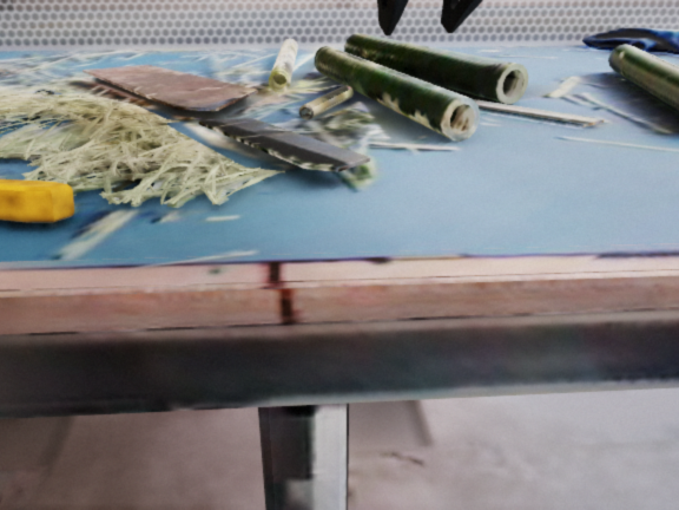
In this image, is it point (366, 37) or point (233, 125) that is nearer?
point (233, 125)

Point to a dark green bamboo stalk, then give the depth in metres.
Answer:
(388, 87), 0.420 metres

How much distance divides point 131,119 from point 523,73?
0.29m

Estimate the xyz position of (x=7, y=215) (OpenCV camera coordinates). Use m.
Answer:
(-0.136, -0.016, 0.239)

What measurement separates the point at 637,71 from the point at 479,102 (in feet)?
0.52

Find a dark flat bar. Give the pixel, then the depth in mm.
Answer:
(311, 152), 301 mm

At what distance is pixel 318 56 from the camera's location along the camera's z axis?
0.55m

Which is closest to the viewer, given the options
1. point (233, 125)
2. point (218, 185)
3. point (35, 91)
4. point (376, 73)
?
point (218, 185)

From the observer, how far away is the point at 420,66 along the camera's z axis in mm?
515

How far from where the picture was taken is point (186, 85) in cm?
47.2

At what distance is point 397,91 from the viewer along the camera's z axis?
1.337 feet

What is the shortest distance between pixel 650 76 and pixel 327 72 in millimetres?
263

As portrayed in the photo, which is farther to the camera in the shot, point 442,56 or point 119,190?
point 442,56

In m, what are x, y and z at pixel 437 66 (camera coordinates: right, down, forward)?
(0.081, -0.156, 0.495)

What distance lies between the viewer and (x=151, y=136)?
14.07 inches

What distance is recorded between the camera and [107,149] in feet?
1.09

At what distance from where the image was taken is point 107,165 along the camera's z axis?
311 millimetres

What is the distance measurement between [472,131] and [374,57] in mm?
243

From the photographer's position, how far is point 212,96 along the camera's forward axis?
0.44 metres
